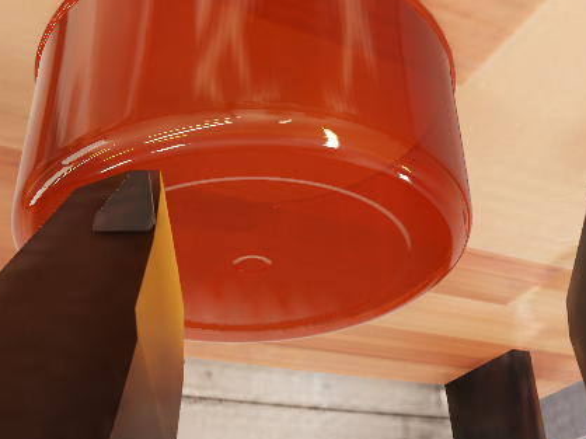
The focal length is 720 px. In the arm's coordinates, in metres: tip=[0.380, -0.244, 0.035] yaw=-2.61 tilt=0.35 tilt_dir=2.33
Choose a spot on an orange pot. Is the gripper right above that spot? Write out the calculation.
Orange pot: at (149, 63)
Where the gripper would land: (367, 138)
Offset right in the image ≈ -0.030 m
Offset up in the image ≈ 0.006 m
Image right, in the arm's axes = (cos(yaw), sin(yaw)) = (cos(-2.61), sin(-2.61)) = (-0.862, -0.507)
Image up, in the arm's axes = (-sin(yaw), cos(yaw)) = (0.507, -0.862)
Move = offset right * image right + offset up * image up = -0.030 * (-0.862, -0.507) + 0.006 * (0.507, -0.862) = (0.029, 0.010) m
Goal = tip + move = (0.380, -0.244) + (0.029, 0.010) = (0.409, -0.234) m
Distance to move = sqrt(0.029^2 + 0.010^2) = 0.031 m
Lined up (within 0.02 m)? 0.031 >= 0.02, so no
